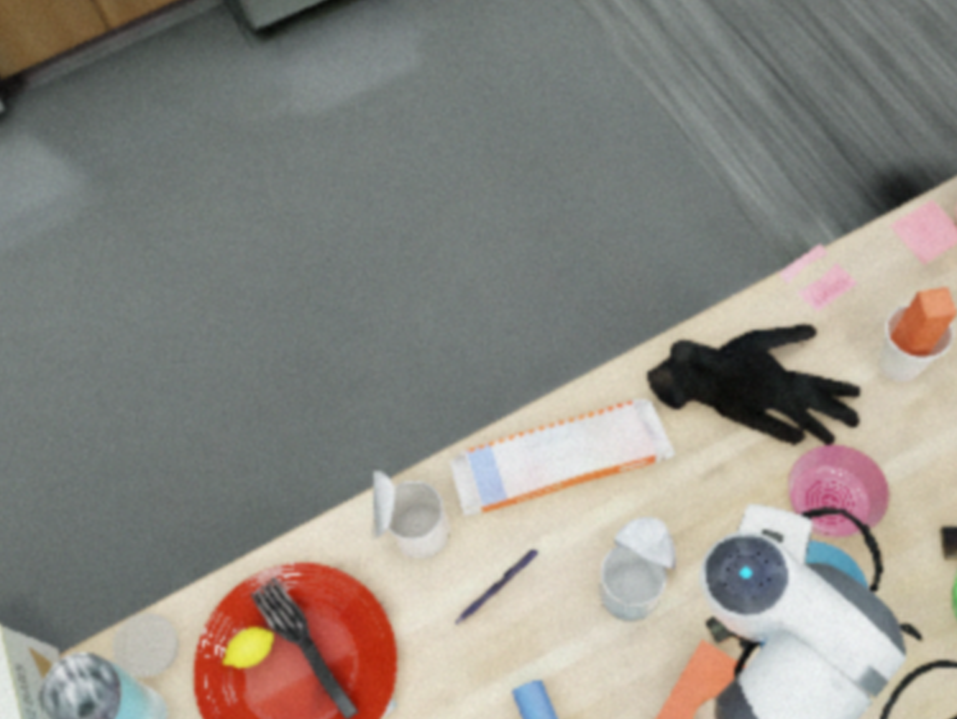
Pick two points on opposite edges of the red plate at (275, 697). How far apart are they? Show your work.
Physical size: about 25.8 cm
Edges: (194, 669), (396, 669)
Size in pixels = 396 - 194 = 202 px
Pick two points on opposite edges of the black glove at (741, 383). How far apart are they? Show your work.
Physical size: about 26.6 cm
Edges: (649, 383), (857, 383)
Size in pixels = 857 - 649 = 208 px
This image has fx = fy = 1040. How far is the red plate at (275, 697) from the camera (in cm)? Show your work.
Distance from the camera = focal length * physical size / size in pixels = 1040 * 25.8 / 202 = 132.8 cm
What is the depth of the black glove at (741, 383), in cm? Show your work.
Distance from the camera = focal length * physical size / size in pixels = 1040 * 26.6 / 208 = 133.0 cm
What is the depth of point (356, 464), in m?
2.520
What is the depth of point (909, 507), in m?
1.310
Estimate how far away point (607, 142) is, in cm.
282.5
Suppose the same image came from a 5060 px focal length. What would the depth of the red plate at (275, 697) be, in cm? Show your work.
Distance from the camera = focal length * physical size / size in pixels = 5060 * 25.8 / 202 = 646.3 cm
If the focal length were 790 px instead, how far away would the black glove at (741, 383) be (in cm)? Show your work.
Distance from the camera = focal length * physical size / size in pixels = 790 * 26.6 / 208 = 101.0 cm
